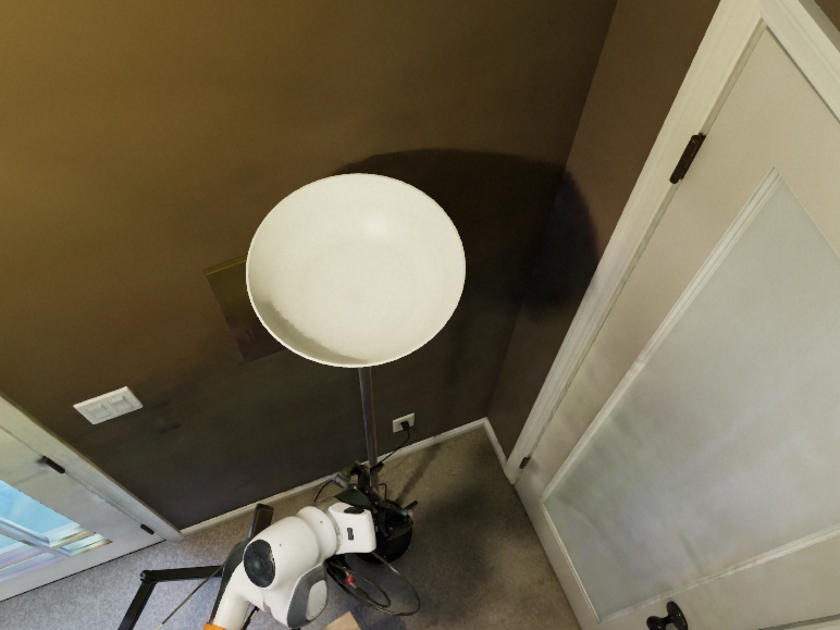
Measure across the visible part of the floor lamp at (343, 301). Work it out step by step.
True span ≈ 26.1 cm
Edge pixels: (248, 253), (425, 343)
Span in pixels = √((425 - 248)² + (343 - 253)²) = 199 px
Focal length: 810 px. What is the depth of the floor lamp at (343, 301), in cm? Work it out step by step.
Depth = focal length × true span / span in pixels = 810 × 26.1 / 199 = 106.2 cm
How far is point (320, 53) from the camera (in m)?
1.021
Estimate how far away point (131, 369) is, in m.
1.587
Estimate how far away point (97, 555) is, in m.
2.627
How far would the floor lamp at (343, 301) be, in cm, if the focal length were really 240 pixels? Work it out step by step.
Depth = focal length × true span / span in pixels = 240 × 26.1 / 199 = 31.5 cm
